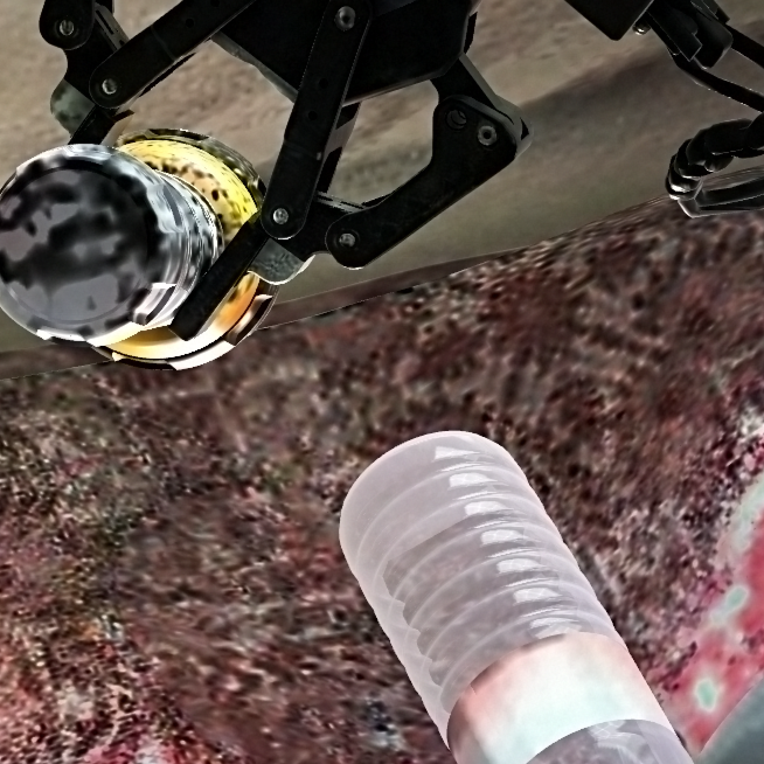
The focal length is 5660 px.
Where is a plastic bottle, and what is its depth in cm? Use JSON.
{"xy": [585, 717], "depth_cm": 168.6}
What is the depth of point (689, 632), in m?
1.738
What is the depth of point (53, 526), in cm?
179.5
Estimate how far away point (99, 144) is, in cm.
151.5
